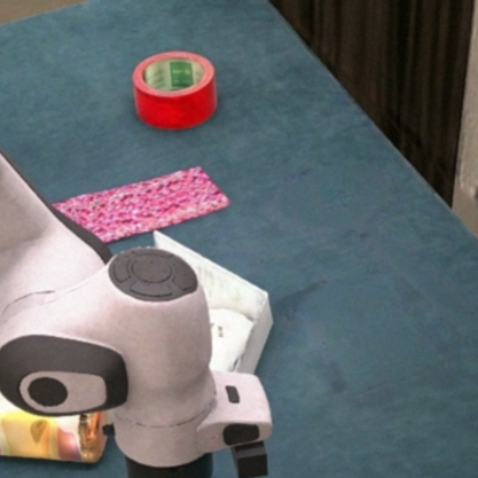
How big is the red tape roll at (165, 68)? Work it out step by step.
Physical span: about 9.9 cm
Opposite edges: (134, 94), (215, 86)
Span in the image = sqrt((215 - 134)^2 + (94 - 86)^2) = 81 px
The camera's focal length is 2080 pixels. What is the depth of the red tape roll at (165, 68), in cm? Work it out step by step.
Distance from the camera = focal length * physical span / span in the image = 2080 * 9.9 / 81 = 254.2 cm
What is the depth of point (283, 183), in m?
2.425
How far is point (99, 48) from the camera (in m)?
2.691
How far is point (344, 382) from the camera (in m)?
2.146
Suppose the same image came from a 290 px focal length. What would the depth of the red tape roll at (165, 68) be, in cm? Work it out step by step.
Distance from the camera = focal length * physical span / span in the image = 290 * 9.9 / 81 = 35.4 cm
